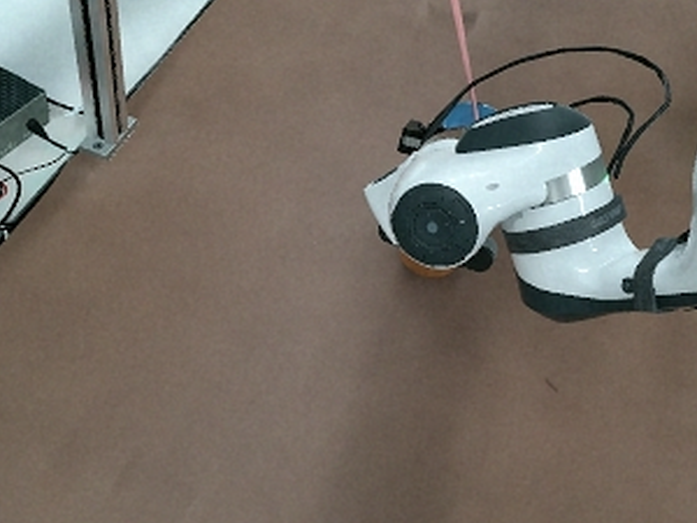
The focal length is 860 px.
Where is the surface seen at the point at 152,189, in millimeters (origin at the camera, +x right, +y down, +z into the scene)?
(-256, -96, 1155)

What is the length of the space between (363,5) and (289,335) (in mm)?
681

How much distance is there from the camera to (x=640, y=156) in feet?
4.323

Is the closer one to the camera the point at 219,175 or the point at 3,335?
the point at 3,335

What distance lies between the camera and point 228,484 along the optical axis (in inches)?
36.44

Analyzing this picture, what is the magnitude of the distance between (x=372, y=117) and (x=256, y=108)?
173 millimetres

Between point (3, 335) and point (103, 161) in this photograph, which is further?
point (103, 161)

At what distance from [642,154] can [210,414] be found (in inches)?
30.85

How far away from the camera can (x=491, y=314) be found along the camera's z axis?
1.097 meters

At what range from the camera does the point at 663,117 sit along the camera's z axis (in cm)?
138.5

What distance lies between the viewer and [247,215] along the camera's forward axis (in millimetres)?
1148

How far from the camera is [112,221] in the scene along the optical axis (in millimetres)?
1115

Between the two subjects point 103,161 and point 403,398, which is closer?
point 403,398

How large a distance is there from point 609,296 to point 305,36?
883mm

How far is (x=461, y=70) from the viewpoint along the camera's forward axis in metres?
1.389

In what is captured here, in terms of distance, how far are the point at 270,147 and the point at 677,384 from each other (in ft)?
2.081

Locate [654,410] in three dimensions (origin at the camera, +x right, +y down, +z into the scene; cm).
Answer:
(37.5, 18.2, 103.9)

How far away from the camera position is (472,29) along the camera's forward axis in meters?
1.464

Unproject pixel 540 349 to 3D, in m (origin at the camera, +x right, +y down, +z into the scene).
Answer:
(0.242, 0.111, 1.073)

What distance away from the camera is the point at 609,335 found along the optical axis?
3.607 feet

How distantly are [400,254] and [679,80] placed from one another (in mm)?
678
